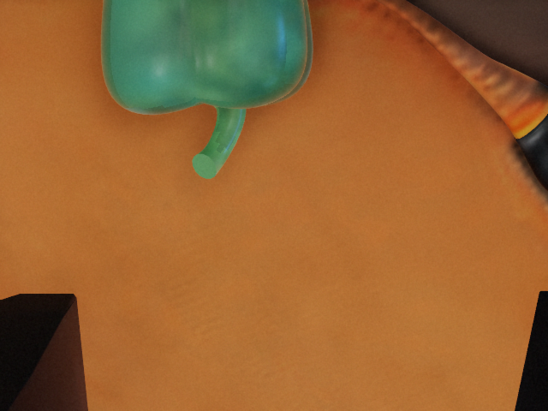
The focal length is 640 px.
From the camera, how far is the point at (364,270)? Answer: Around 19.3 cm.
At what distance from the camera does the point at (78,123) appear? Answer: 17.8 cm or so.
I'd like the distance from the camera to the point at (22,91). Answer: Looks like 17.5 cm.
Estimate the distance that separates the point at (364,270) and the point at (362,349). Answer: roughly 2.8 cm
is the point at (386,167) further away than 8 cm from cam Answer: Yep
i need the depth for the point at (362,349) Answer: Looks like 20.2 cm.
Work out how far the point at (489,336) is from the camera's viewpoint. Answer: Roughly 20.0 cm from the viewpoint.
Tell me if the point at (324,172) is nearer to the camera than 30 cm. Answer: Yep
